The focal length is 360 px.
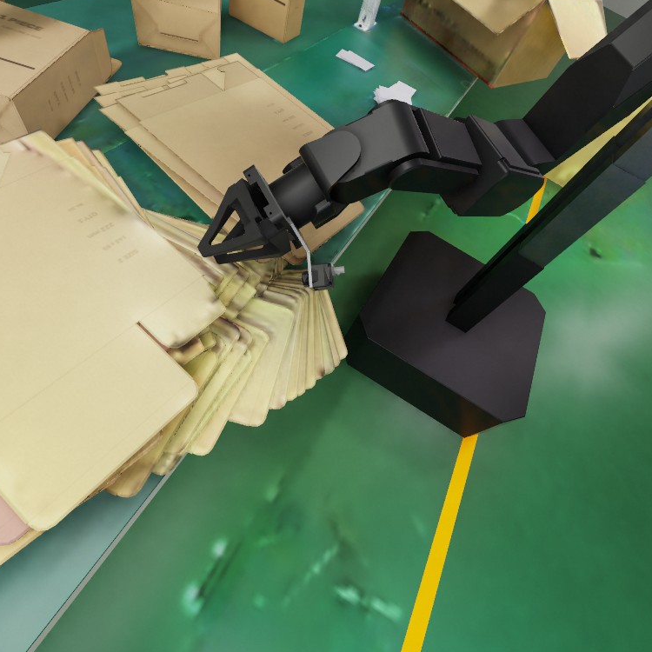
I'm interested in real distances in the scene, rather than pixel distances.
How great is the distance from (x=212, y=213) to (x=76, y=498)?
35.4 centimetres

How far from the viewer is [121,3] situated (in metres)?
0.816

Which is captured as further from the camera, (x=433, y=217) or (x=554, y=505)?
(x=433, y=217)

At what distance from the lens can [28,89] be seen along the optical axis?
1.613 feet

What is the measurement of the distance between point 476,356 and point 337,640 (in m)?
0.886

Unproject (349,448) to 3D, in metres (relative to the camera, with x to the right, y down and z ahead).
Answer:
(0.076, 0.402, 1.169)

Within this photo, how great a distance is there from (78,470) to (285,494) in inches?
33.61

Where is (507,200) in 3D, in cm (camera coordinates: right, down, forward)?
(26.0, -18.0, 51.1)

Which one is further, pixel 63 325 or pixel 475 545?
pixel 475 545

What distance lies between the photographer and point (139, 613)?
846mm

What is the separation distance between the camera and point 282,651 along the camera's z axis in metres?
0.878

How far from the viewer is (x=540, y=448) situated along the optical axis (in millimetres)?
1352

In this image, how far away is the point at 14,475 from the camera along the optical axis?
0.926 feet

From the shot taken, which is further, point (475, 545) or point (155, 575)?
point (475, 545)

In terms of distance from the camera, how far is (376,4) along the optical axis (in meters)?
1.060

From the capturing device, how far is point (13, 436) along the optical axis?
0.293 meters

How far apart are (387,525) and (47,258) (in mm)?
1094
